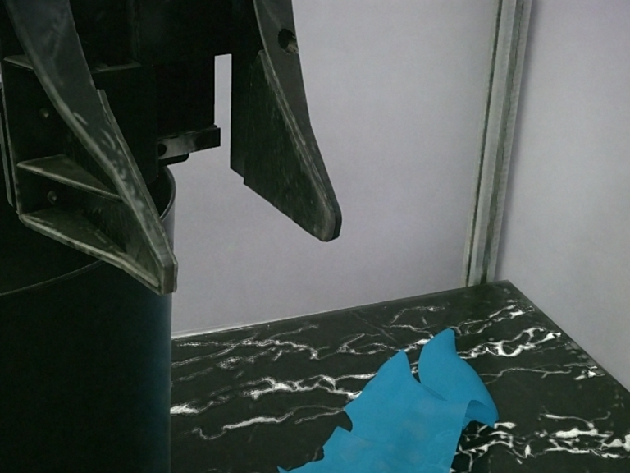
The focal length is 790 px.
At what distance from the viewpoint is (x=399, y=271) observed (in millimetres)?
936

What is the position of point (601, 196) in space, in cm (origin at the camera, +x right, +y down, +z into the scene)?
(27.3, -3.8, 75.6)

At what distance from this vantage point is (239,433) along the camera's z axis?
2.241 ft

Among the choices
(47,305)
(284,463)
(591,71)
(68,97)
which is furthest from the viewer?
(591,71)

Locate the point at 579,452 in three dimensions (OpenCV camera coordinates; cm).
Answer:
(22.3, 18.2, 66.8)

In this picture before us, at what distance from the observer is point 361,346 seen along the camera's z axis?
799mm

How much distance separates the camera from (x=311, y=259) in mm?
889

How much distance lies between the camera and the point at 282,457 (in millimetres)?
658

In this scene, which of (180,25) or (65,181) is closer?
(65,181)

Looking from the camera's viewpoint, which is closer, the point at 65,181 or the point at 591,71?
the point at 65,181

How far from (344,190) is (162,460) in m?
0.41

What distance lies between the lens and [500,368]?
2.529 feet

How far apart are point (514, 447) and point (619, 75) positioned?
1.118ft

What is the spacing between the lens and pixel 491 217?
91.1cm

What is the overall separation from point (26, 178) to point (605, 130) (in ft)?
1.93

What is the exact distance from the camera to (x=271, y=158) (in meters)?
0.31

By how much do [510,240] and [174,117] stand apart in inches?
25.23
